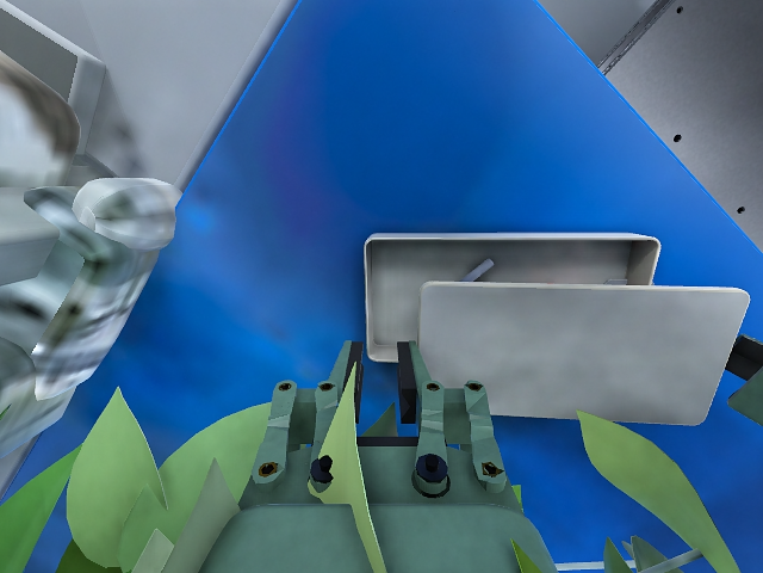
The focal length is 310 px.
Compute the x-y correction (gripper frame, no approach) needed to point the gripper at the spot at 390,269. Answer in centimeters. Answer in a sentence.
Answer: It's 0.7 centimeters to the right and 5.0 centimeters up in the gripper's frame.
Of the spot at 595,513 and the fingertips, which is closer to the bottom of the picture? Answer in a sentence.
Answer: The spot at 595,513 is closer to the bottom edge than the fingertips.
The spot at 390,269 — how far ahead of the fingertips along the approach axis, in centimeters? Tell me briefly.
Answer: About 3.8 centimeters.
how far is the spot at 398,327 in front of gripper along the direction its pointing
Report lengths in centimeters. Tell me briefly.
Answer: Looks like 3.7 centimeters.
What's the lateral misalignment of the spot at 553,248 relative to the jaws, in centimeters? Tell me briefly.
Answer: Close to 11.8 centimeters to the right.
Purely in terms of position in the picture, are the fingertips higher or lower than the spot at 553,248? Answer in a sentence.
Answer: In the picture, the fingertips appear lower than the spot at 553,248.
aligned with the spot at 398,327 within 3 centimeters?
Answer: Yes.
